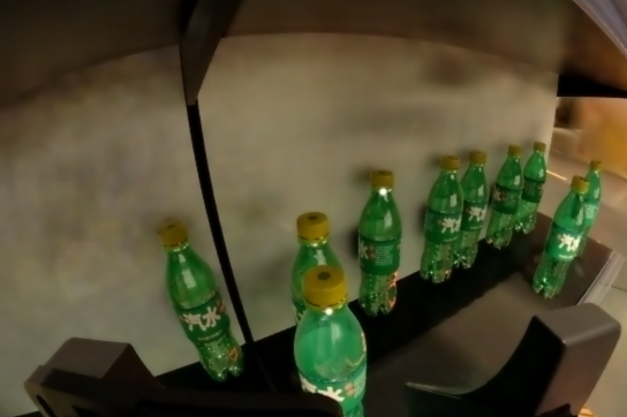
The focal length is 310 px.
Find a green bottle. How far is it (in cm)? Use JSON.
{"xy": [331, 366], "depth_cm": 22.0}
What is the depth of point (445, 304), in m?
0.505
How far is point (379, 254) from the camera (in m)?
0.419
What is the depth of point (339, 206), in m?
0.423
